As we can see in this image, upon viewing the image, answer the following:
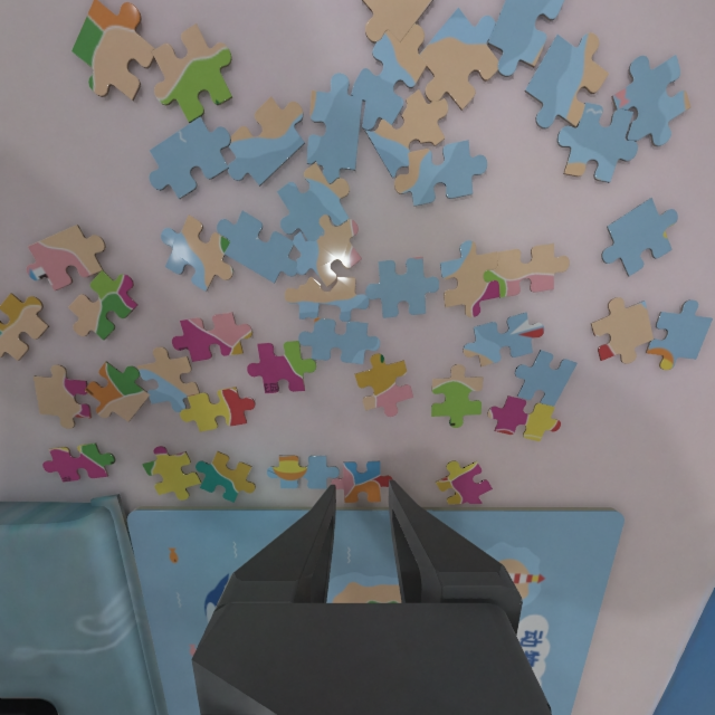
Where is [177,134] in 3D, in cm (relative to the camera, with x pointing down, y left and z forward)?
(-9.8, 8.0, 11.1)

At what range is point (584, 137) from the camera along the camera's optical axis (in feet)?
0.367

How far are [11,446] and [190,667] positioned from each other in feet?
0.614

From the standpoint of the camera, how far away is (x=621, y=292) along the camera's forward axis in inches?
5.02

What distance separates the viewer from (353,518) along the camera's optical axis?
15.0 cm

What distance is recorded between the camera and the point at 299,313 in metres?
0.127

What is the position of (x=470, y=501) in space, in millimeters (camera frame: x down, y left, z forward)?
(86, -68, 151)

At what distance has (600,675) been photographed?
0.184m

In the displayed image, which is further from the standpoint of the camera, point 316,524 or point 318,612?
point 316,524

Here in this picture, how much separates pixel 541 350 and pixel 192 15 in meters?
0.216

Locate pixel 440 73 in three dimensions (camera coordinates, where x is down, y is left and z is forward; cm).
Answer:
(-12.1, -3.5, 10.7)

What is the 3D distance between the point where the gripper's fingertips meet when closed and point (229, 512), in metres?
0.081

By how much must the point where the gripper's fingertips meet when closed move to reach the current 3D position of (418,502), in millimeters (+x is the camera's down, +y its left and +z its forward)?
(13, -34, 13)

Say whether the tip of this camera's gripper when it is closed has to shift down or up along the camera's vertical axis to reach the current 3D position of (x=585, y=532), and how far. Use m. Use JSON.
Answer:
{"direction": "down", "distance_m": 0.032}

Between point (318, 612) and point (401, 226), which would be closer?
point (318, 612)

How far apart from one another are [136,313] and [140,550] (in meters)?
0.145

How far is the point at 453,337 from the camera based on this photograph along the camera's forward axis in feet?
0.433

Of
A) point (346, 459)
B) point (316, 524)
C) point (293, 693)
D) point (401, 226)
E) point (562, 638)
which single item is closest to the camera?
point (293, 693)

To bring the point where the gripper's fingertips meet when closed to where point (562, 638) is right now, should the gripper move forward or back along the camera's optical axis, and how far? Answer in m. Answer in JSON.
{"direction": "forward", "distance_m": 0.032}

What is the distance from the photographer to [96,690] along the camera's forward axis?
0.164 metres

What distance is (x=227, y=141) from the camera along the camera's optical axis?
0.112 metres

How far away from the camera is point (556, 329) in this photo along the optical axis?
131 millimetres

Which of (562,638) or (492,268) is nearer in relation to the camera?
(492,268)

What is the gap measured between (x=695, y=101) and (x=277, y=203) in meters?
0.191

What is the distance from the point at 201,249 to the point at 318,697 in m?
0.154

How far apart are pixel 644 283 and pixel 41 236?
11.69 inches

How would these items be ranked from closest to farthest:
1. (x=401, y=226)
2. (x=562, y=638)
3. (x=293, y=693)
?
(x=293, y=693), (x=401, y=226), (x=562, y=638)
